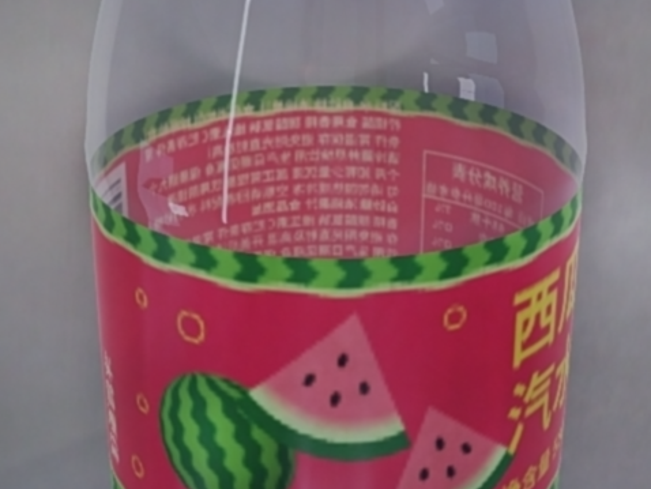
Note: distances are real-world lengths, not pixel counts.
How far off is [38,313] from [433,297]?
0.09m

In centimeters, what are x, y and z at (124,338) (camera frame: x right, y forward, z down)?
(-2.3, 12.1, 1.1)

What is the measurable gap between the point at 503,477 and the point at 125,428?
0.149ft

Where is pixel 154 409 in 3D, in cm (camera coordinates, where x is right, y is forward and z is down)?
(-2.0, 12.0, 1.9)

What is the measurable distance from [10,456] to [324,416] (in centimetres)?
9.0

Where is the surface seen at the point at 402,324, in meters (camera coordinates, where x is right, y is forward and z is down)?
(0.008, 0.107, 0.008)

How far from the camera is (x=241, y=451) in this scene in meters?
0.12

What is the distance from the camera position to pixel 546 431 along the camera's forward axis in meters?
0.13

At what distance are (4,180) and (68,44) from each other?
0.078ft

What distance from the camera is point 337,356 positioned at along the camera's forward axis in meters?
0.11

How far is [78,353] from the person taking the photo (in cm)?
17.3

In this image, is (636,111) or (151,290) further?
(636,111)

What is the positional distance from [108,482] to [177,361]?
0.263 feet

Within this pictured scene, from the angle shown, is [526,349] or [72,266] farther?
[72,266]

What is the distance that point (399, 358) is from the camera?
0.11 metres

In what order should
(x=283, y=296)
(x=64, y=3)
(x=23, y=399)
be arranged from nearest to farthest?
1. (x=283, y=296)
2. (x=64, y=3)
3. (x=23, y=399)

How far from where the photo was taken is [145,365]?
0.12 metres

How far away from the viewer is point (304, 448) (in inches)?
4.43

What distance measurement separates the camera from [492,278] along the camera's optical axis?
0.11 metres

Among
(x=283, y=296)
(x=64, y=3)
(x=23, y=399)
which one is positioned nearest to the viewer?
(x=283, y=296)

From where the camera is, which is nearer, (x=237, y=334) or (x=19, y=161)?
(x=237, y=334)

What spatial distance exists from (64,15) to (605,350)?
10.9 centimetres

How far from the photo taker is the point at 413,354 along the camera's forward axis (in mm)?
109
